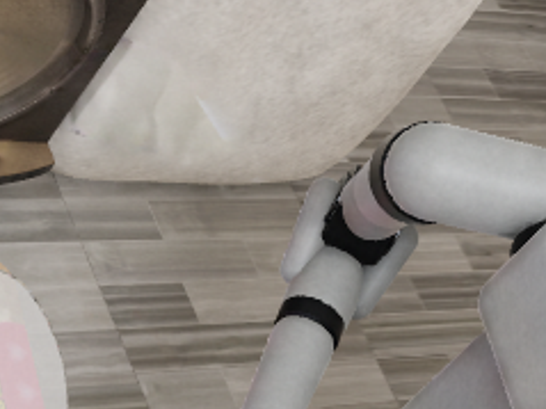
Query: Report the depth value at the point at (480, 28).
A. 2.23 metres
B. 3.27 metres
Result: B.
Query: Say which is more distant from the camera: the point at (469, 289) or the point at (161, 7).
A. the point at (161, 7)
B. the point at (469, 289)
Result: B.
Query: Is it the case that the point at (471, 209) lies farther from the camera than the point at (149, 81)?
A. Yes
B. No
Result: B.
